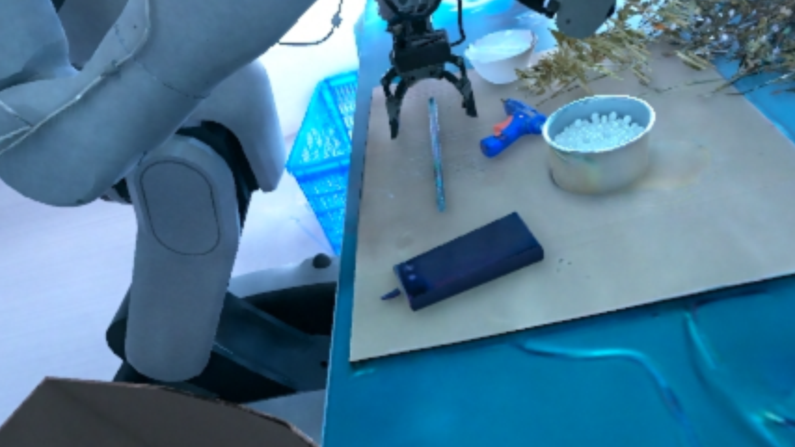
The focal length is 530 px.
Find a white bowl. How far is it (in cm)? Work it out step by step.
Pixel: (496, 53)
Edges: (465, 56), (532, 56)
Span in pixels = 532 - 465 = 67 px
Actual span: about 11.3 cm
Distance from the camera = focal length * actual span / span in pixels = 530 * 11.3 / 67 = 89.4 cm
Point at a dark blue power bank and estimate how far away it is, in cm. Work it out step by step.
Pixel: (417, 274)
Edges: (402, 290), (532, 234)
Span in pixels = sqrt((532 - 402)^2 + (290 - 234)^2) = 142 px
Actual span: about 14.7 cm
Distance from the camera = focal length * actual span / span in pixels = 530 * 14.7 / 142 = 54.9 cm
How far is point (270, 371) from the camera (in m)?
1.117
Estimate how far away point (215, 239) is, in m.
0.794
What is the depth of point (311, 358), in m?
1.192
